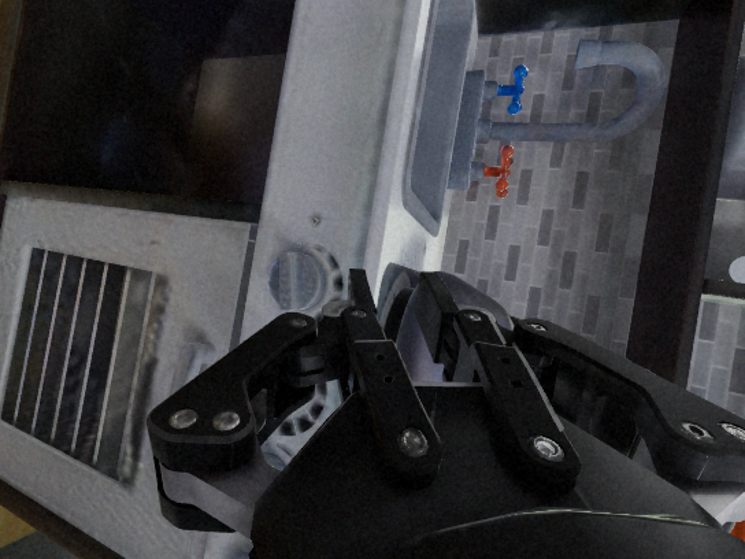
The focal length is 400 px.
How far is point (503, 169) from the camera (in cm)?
41.8
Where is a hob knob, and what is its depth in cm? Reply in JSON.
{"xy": [306, 285], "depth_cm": 26.6}
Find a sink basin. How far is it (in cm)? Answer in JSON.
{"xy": [434, 69], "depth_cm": 42.6}
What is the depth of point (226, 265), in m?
0.315
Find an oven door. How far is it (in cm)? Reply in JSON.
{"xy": [97, 337], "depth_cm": 37.6}
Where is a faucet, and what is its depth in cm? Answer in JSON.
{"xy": [616, 54], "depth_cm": 34.1}
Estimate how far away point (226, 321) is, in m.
0.310
